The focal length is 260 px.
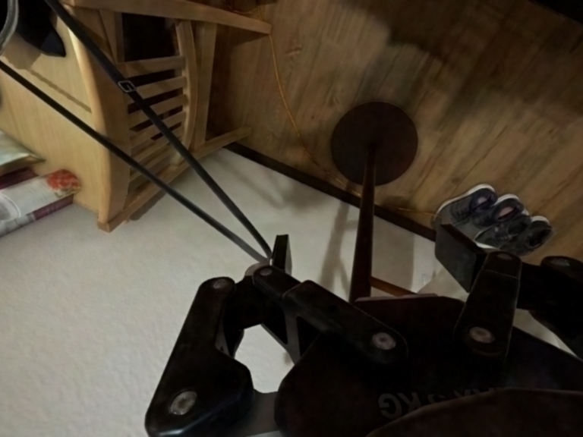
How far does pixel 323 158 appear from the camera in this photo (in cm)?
131.3

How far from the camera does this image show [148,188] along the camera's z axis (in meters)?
0.767

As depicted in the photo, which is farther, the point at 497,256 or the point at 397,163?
the point at 397,163

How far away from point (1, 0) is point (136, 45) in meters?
0.391

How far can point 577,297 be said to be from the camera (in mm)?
96

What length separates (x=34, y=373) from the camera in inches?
19.25

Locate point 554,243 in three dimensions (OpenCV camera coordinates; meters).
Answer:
(1.286, 0.124, 1.189)

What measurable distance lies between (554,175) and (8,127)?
1859 millimetres

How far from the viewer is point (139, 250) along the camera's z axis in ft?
2.422

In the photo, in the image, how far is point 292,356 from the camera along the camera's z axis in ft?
0.330

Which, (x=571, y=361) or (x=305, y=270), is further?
(x=305, y=270)

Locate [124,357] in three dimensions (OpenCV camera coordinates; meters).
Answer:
(-0.325, 0.273, 0.541)

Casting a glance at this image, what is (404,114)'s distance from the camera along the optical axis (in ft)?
3.548

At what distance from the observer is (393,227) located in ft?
4.077

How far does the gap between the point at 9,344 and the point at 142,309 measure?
203mm

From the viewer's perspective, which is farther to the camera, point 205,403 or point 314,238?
point 314,238

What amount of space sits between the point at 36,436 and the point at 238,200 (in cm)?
75.2
